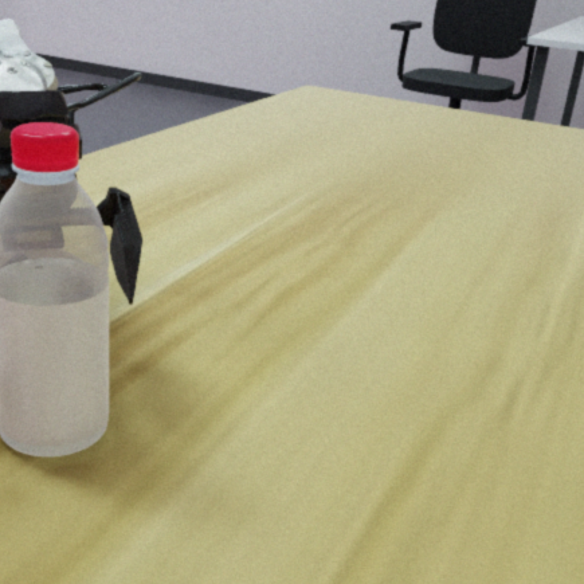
Need the closer of pixel (314, 290) and the bottle seen at (71, 309) to the camera. Format: JSON
Answer: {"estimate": "bottle seen at (71, 309)"}
Is pixel (187, 408) in front of pixel (277, 332), as seen from the camera? Format: JSON
Answer: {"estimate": true}
I'd like to know which is nearer the camera: pixel (332, 136) or pixel (423, 402). Format: JSON
Answer: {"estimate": "pixel (423, 402)"}
I want the one farther from the camera, pixel (470, 212) or pixel (270, 406). Format: JSON
Answer: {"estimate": "pixel (470, 212)"}
